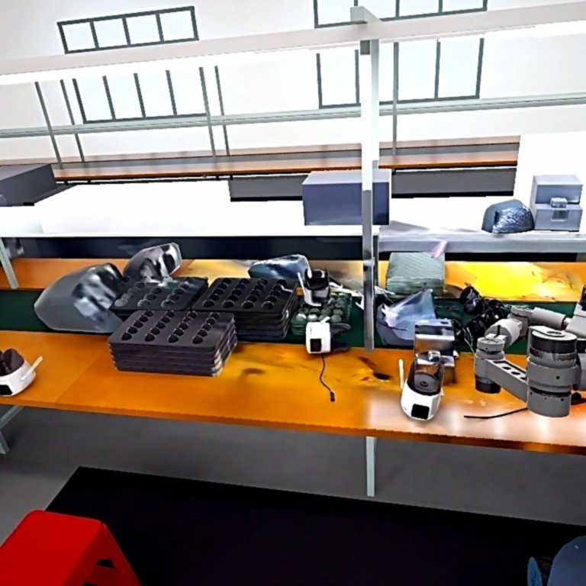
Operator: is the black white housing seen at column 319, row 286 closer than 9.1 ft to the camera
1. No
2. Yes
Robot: 2
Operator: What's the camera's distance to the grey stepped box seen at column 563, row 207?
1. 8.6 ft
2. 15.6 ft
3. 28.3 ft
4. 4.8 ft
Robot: 4
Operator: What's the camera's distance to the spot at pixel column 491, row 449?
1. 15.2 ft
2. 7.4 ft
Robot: 2
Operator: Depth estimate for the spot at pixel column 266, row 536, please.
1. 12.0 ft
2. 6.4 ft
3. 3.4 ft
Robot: 2
